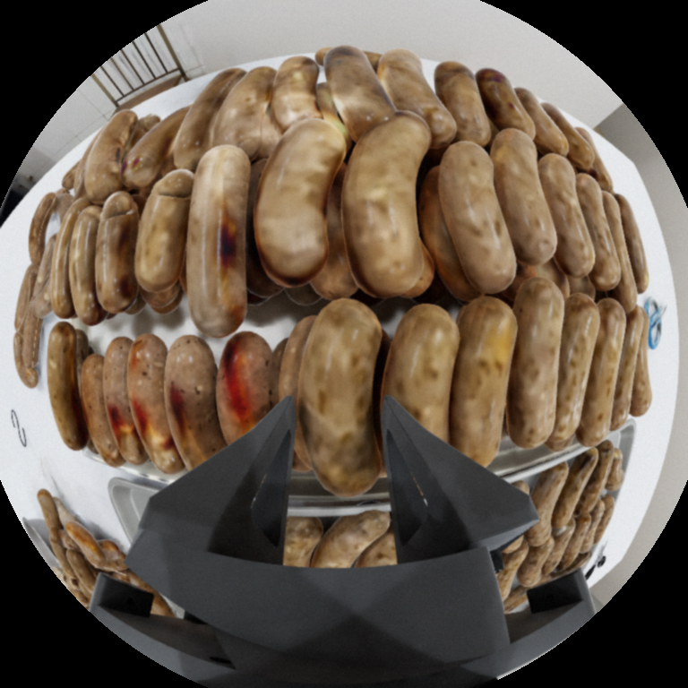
**Question:** I'm trying to tell which is farther from the camera, the surface at (338, 262) or the surface at (395, 425).
**Answer:** The surface at (338, 262).

**Question:** For this image, determine the depth of the surface at (296, 234).
**Answer:** About 101 millimeters.

**Question:** Please tell me the depth of the sausage at (325, 439) as seen from the camera.
**Answer:** About 101 millimeters.

**Question:** Checking: how far is the surface at (392, 415) from my camera right now?
**Answer:** About 89 millimeters.

**Question:** From the camera, how far is the surface at (334, 239)?
**Answer:** About 123 millimeters.

**Question:** What's the difference between how far the surface at (362, 537) is and how far the surface at (451, 374) is from the camera?
**Answer:** About 39 millimeters.

**Question:** From the surface at (362, 537), how far is the sausage at (325, 439)?
**Answer:** About 113 millimeters.

